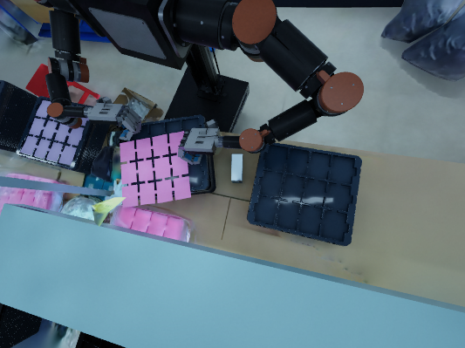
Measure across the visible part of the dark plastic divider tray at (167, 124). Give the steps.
Real span ≈ 11.6 cm
Edge pixels: (164, 119), (168, 143)
Span in the image = √((168 - 164)² + (143 - 119)²) = 24 px
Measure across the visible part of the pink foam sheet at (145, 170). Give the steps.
Real span ≈ 32.1 cm
Edge pixels: (121, 173), (187, 165)
Span in the image = √((187 - 121)² + (173 - 165)²) = 66 px
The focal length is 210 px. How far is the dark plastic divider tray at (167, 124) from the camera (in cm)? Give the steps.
Distance = focal length × real span / span in the image = 210 × 11.6 / 24 = 101.5 cm
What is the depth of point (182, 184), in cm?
91.7
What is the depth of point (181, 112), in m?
1.587
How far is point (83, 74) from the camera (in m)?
1.015
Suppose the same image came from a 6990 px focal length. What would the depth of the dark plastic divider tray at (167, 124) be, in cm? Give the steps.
Distance = focal length × real span / span in the image = 6990 × 11.6 / 24 = 3378.5 cm
